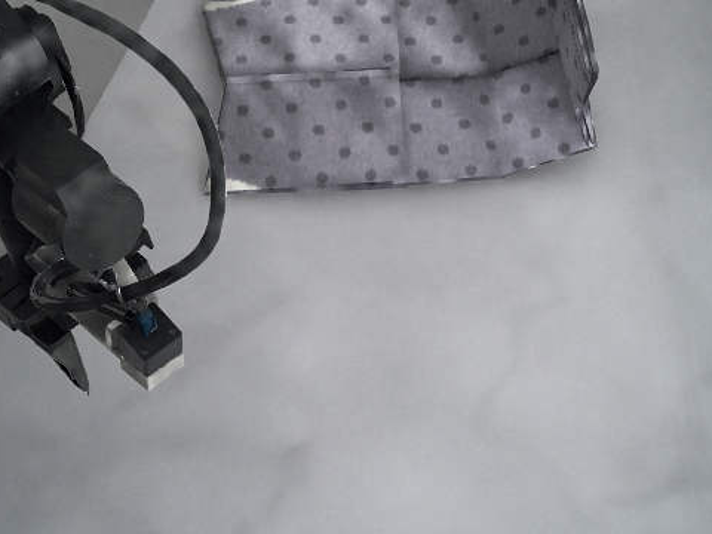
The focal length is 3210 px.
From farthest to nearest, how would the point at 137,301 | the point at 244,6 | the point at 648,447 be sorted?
the point at 244,6
the point at 648,447
the point at 137,301

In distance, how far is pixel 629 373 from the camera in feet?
7.50

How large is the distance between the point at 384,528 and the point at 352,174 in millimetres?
276

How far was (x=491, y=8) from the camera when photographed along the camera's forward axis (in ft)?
7.91

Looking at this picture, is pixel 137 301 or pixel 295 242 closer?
pixel 137 301

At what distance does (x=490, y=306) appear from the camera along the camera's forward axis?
2.31 meters

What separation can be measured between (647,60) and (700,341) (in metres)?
0.24

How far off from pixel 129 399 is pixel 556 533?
0.32m

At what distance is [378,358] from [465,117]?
201mm

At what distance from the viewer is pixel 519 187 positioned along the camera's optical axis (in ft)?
7.74

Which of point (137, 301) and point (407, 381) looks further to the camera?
point (407, 381)

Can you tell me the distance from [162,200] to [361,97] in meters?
0.16

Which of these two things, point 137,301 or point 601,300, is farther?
point 601,300

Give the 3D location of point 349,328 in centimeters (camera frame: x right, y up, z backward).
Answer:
(-0.5, -4.4, -230.1)

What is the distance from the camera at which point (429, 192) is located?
235.5 cm

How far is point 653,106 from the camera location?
7.849ft

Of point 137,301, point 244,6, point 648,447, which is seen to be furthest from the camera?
point 244,6

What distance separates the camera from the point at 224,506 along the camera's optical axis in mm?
2233

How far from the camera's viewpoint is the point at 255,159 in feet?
7.70

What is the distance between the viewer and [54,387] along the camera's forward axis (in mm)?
2276

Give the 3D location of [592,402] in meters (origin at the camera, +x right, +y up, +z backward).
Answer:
(0.168, -0.096, -2.274)

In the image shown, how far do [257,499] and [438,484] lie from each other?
0.13m

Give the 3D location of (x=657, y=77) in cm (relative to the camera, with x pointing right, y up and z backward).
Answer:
(22.6, 14.2, -240.4)
